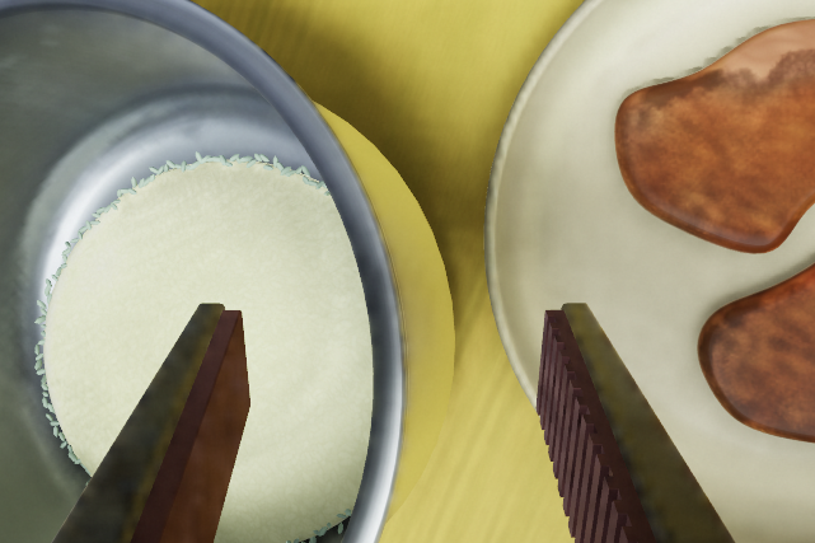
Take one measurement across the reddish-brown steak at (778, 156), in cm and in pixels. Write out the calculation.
Physical size: about 5.7 cm
Endpoints: (729, 51), (805, 213)
Size in pixels = sqrt((805 - 729)^2 + (213 - 51)^2) = 179 px
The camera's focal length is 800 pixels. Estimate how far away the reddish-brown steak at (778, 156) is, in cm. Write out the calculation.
Distance = focal length * physical size / size in pixels = 800 * 5.7 / 179 = 25.5 cm
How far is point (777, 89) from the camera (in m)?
0.25
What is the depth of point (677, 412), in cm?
27.3
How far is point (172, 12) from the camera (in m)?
0.20
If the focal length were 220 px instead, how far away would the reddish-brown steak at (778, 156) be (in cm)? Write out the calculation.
Distance = focal length * physical size / size in pixels = 220 * 5.7 / 179 = 7.0 cm
